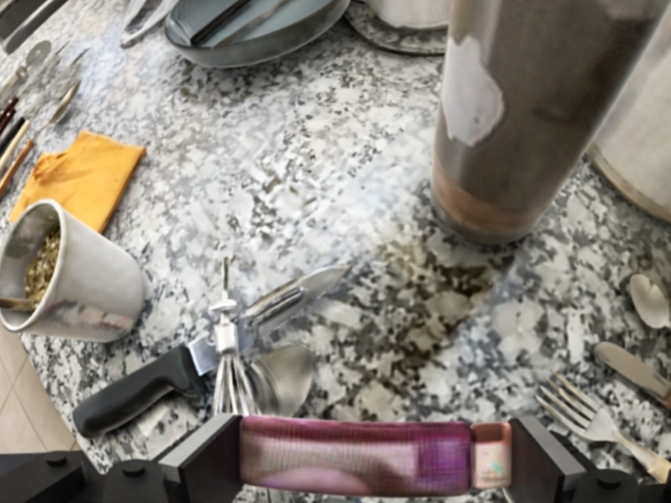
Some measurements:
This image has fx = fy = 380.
- From the camera, how far is the black handled knife @ (139, 392) (millimetres)?
= 200
- For this image, is the thermos @ (525, 18) less than 200 millimeters away from the camera? Return a boolean.
= true
- the purple lighter @ (414, 451) vs the cream handled fork @ (604, 421), which is further away
= cream handled fork
- Camera distance of the small wooden handled knife @ (655, 383) (millimetres)?
= 161
- For this image, determine the depth of the spot at (450, 0). Give it in millimetres.
= 261
- Work out whether the spot at (41, 320) or the spot at (102, 186) is the more distant one.
= spot at (102, 186)
